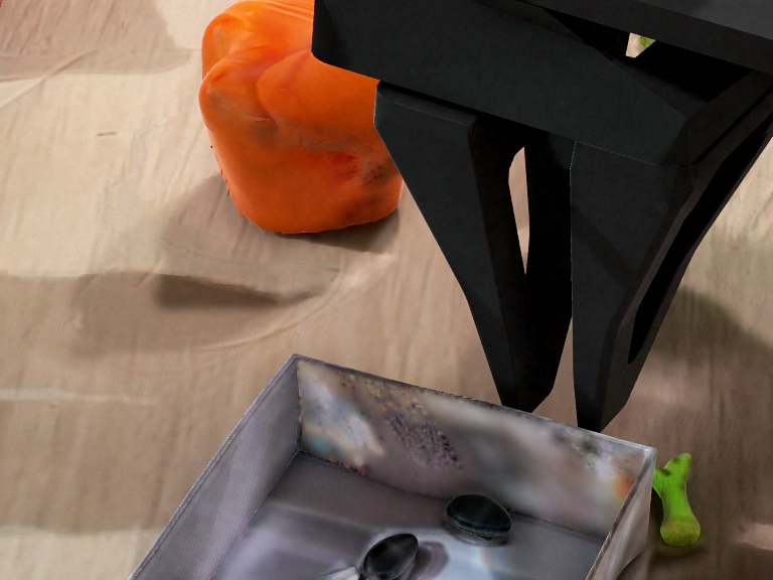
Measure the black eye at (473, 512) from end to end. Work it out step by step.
Real span ≈ 1.3 cm
Edges: (447, 502), (511, 527)
Apparent span = sqrt((511 - 447)^2 + (527 - 502)^2) = 69 px
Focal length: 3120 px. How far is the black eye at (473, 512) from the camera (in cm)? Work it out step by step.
Distance from the camera = focal length * real span / apparent span = 3120 * 1.3 / 69 = 58.8 cm
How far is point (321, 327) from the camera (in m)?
0.621
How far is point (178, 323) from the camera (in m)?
0.623
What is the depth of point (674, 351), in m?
0.613
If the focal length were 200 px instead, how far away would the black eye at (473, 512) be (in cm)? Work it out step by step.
Distance from the camera = focal length * real span / apparent span = 200 * 1.3 / 69 = 3.8 cm
